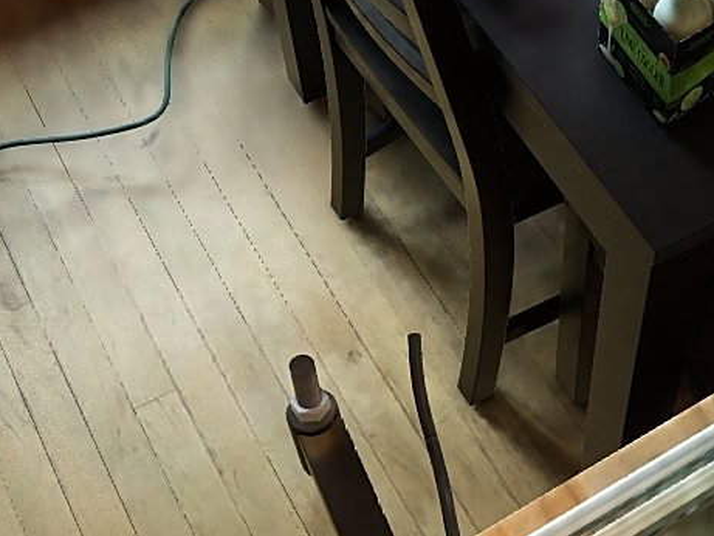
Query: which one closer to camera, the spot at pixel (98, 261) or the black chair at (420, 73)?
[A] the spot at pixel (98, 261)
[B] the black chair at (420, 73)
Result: B
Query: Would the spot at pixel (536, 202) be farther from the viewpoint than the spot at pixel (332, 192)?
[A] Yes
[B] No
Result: B
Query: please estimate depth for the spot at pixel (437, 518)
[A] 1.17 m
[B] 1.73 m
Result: B
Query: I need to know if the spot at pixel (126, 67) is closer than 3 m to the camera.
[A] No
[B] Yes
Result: B
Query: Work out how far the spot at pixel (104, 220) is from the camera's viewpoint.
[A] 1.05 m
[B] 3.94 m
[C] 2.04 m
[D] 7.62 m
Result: C
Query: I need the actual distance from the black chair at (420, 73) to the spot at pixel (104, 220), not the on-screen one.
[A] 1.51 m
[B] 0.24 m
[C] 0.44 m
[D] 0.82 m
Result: D
